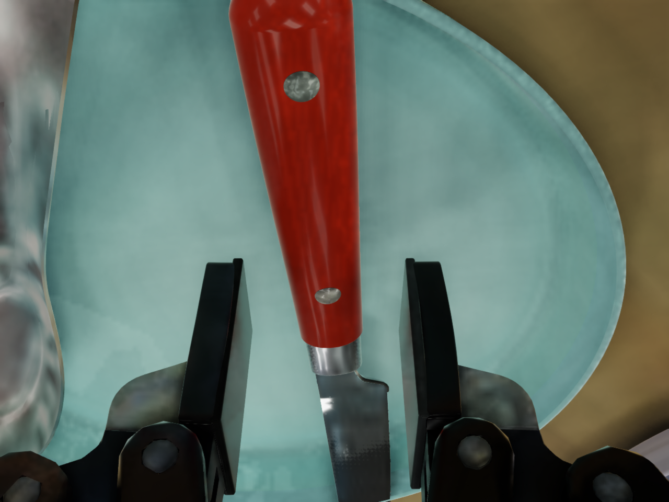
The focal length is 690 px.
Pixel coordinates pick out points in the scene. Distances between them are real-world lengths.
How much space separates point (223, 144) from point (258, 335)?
6.4 cm

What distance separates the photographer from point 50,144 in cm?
11.7

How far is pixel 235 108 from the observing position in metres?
0.137

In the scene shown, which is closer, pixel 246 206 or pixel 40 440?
pixel 246 206

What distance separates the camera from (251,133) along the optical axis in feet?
0.463

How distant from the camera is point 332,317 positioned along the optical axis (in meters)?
0.144

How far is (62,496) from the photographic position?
94 millimetres

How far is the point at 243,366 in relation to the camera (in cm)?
13.2

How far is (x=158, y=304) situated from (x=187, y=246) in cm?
2.4

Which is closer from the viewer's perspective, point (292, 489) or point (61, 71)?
point (61, 71)

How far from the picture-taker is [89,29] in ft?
0.411

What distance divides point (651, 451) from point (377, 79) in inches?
6.16

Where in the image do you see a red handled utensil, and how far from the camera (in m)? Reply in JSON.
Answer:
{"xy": [297, 84], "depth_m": 0.100}

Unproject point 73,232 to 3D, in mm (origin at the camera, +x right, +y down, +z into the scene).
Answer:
(-61, -4, 161)

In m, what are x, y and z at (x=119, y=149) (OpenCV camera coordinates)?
(-0.045, -0.021, 0.144)

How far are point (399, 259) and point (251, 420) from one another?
0.085 meters

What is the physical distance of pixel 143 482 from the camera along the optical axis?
0.311ft
